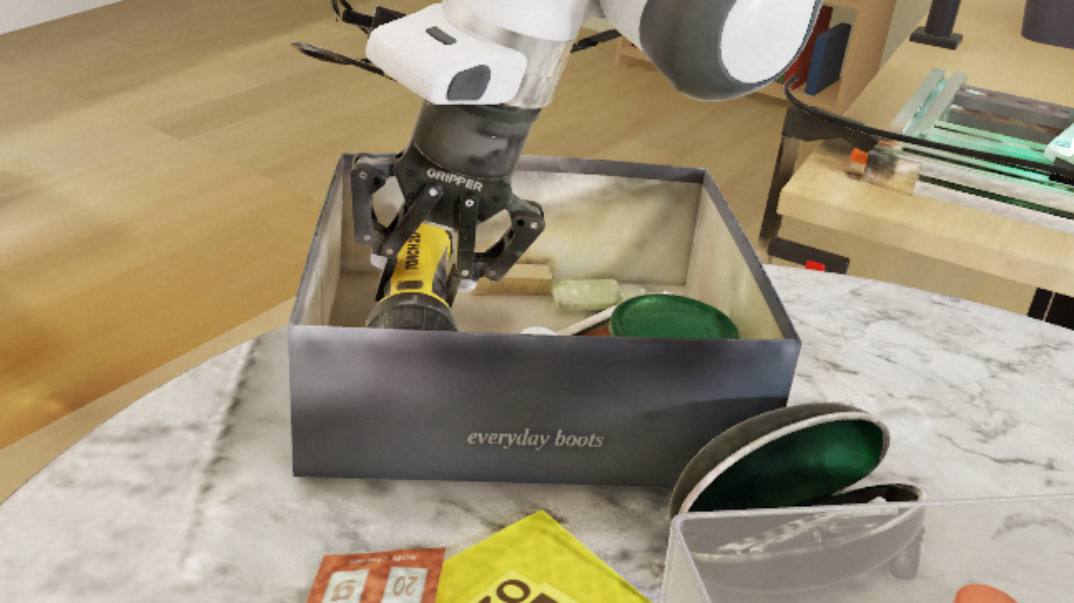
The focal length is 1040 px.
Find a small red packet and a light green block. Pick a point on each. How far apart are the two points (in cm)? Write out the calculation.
Small red packet: pixel (353, 583), depth ≈ 57.7 cm
Light green block: pixel (584, 301), depth ≈ 85.7 cm
Difference across the image ≈ 21.1 cm
Depth difference = 85.7 − 57.7 = 28.0 cm
Distance = √(difference across the image² + depth difference²) = √(21.1² + 28.0²) = 35.1 cm
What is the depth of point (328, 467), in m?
0.66
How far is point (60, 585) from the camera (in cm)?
57.4
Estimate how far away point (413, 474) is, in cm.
66.4
